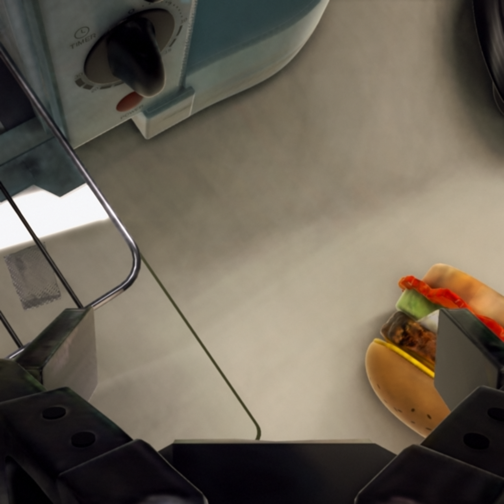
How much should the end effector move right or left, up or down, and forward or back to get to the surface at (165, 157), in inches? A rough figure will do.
2 inches to the left, 1 inch up and 6 inches forward
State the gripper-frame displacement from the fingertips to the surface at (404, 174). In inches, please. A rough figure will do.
3 inches to the right, 1 inch up and 6 inches forward
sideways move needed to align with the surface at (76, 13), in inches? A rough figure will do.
2 inches to the left
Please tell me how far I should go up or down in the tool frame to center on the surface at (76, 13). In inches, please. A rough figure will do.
3 inches up
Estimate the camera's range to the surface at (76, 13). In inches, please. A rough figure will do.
7 inches
